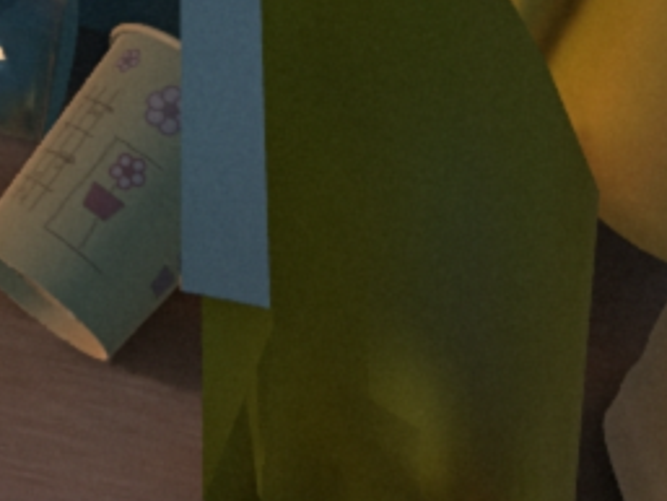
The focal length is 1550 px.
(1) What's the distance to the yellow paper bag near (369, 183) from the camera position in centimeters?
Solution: 26.6
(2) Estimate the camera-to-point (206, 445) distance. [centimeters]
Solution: 21.9
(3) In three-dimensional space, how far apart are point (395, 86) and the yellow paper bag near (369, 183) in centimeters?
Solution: 2.4
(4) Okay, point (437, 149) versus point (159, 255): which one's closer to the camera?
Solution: point (437, 149)
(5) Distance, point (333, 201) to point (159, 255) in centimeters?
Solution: 20.8
